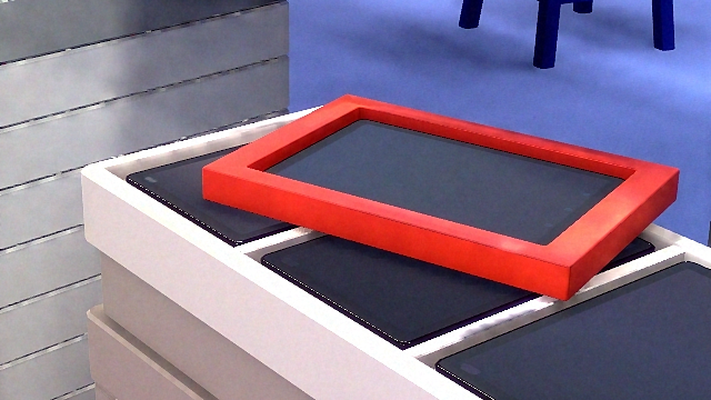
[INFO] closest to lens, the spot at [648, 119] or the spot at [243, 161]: The spot at [243, 161]
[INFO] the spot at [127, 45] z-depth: 1.6 m
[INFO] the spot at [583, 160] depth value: 1.1 m
